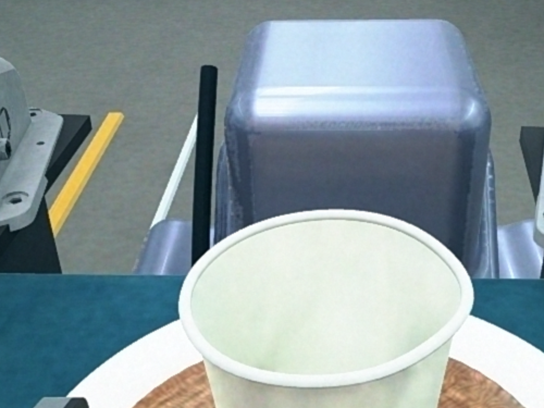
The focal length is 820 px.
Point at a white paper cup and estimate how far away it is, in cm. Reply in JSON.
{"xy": [381, 318], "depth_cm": 24.9}
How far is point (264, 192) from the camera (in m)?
0.642
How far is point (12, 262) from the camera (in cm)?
54.7
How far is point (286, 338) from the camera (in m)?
0.256
